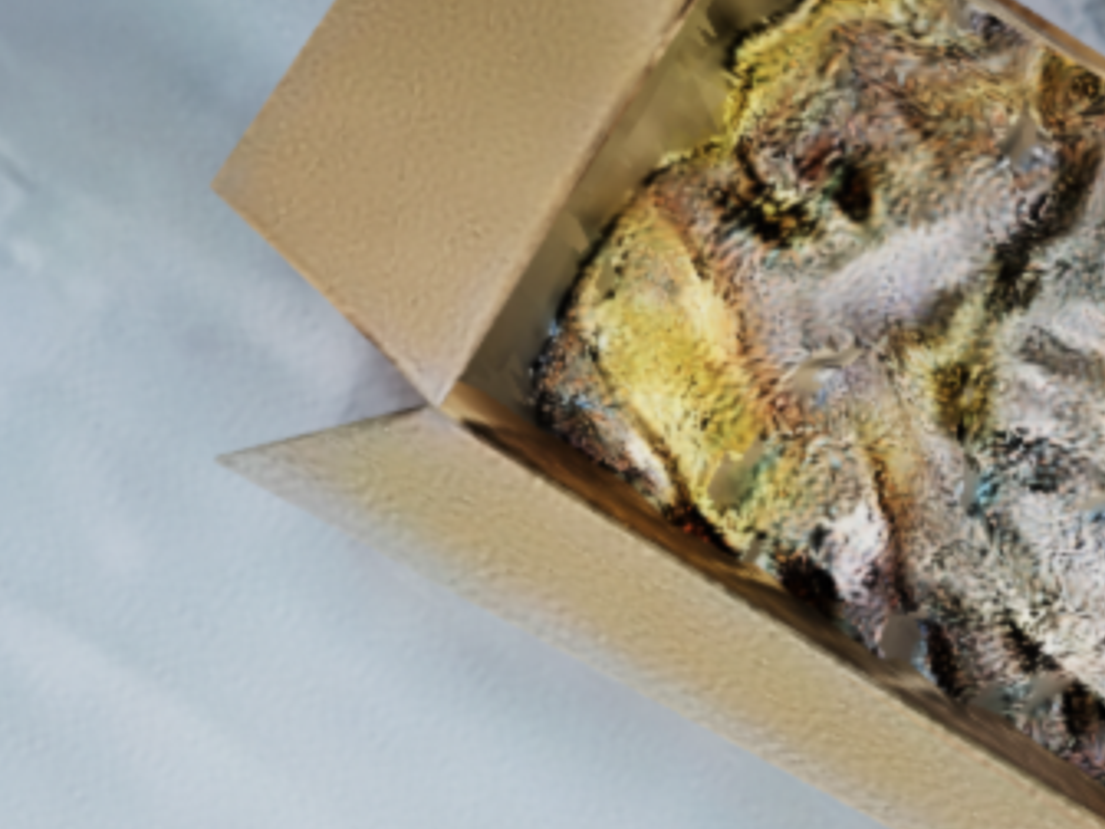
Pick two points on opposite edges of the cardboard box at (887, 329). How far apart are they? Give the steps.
Physical size ≈ 32.4 cm
Opposite edges: (649, 697), (1075, 39)
Apparent size = √((1075 - 649)² + (697 - 39)²) = 784 px
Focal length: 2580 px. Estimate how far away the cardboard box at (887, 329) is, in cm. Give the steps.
Depth = focal length · physical size / apparent size = 2580 · 32.4 / 784 = 106.6 cm
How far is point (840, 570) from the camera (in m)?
1.10
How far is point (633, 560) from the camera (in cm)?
103.5
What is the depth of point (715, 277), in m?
1.04
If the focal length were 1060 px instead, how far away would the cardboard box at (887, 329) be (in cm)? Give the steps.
Depth = focal length · physical size / apparent size = 1060 · 32.4 / 784 = 43.8 cm
